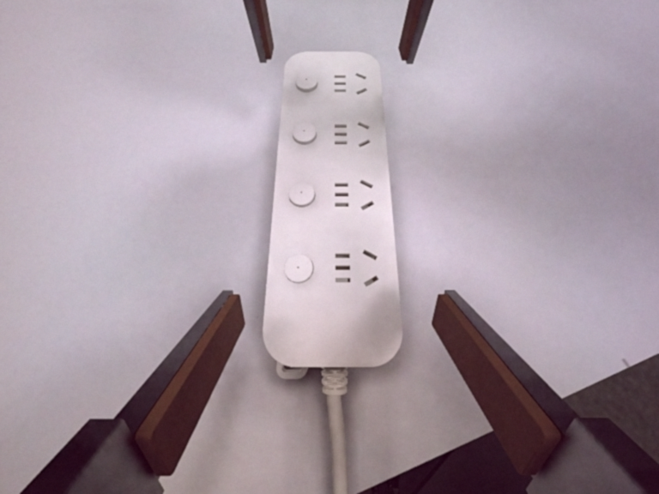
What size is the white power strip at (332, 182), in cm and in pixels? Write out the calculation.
True size ≈ 21.5 cm
Opposite edges: (332, 51), (332, 395)
Size in pixels = 395 - 51 = 344 px
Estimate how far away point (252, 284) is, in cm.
14.6
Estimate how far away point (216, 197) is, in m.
0.164
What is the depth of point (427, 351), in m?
0.134
